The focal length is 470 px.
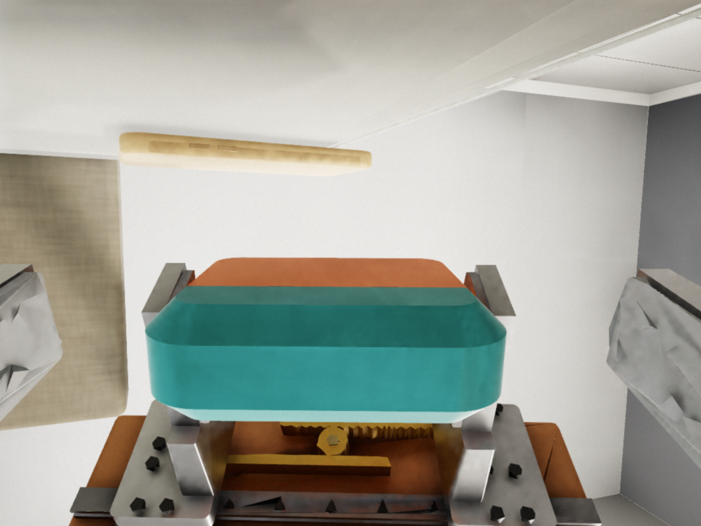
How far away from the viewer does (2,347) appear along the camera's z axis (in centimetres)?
5.9

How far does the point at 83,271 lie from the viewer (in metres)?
0.380

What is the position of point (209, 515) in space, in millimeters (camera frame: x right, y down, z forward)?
(-38, 68, 125)

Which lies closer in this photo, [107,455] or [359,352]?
[359,352]

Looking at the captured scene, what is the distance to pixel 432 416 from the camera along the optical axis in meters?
0.074

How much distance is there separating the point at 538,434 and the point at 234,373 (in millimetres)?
129

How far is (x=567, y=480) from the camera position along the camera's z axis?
14.9 cm

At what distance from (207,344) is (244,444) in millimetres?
101

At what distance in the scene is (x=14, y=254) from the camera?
0.358 m

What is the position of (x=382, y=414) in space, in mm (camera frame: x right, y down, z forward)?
(5, 24, 73)

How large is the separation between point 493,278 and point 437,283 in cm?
2.0

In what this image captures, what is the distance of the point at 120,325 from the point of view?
405 millimetres

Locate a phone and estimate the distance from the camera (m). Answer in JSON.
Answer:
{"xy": [157, 150], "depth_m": 0.240}

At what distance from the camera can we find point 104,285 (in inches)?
15.32

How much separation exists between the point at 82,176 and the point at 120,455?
0.936 ft

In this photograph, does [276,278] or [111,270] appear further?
[111,270]

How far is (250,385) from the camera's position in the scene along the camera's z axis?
70 millimetres

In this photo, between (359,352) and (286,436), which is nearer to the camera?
(359,352)
